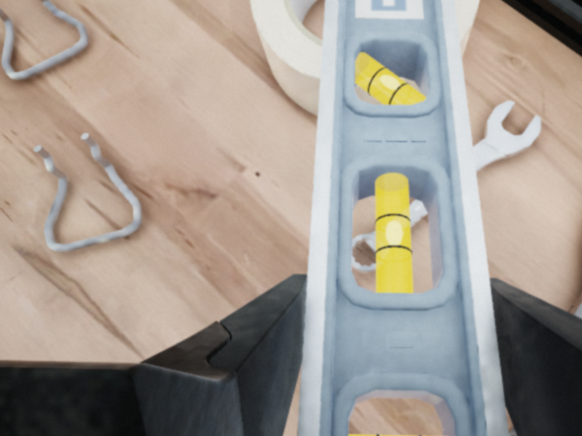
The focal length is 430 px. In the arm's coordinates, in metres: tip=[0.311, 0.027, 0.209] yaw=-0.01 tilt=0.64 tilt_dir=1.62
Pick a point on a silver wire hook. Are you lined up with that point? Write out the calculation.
Silver wire hook: at (36, 68)
Where the gripper would land if lowered straight down: (381, 324)
Gap right in the image ≈ -0.205 m
Gap up in the image ≈ 0.147 m
Image right, in the arm's axes = (cos(yaw), sin(yaw)) = (cos(-0.01), sin(-0.01)) = (1.000, -0.010)
Image up, in the arm's axes = (-sin(yaw), cos(yaw)) = (0.010, 1.000)
Move = gap right × image right + gap up × image up = -0.205 × (1.000, -0.010) + 0.147 × (0.010, 1.000) = (-0.204, 0.149) m
New position = tip + move = (0.311, 0.027) + (-0.204, 0.149) = (0.107, 0.176) m
Length of the move = √((-0.204)² + 0.149²) = 0.253 m
Lined up (within 0.02 m)? 0.253 ≥ 0.02, so no
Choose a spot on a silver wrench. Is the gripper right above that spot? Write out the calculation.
Silver wrench: at (503, 145)
Where the gripper would land if lowered straight down: (381, 324)
Gap right in the image ≈ 0.064 m
Gap up in the image ≈ 0.095 m
Image right, in the arm's axes = (cos(yaw), sin(yaw)) = (cos(-0.01), sin(-0.01)) = (1.000, -0.010)
Image up, in the arm's axes = (-sin(yaw), cos(yaw)) = (0.010, 1.000)
Move = gap right × image right + gap up × image up = 0.064 × (1.000, -0.010) + 0.095 × (0.010, 1.000) = (0.065, 0.094) m
New position = tip + move = (0.311, 0.027) + (0.065, 0.094) = (0.376, 0.121) m
Length of the move = √(0.065² + 0.094²) = 0.114 m
Lined up (within 0.02 m)? 0.114 ≥ 0.02, so no
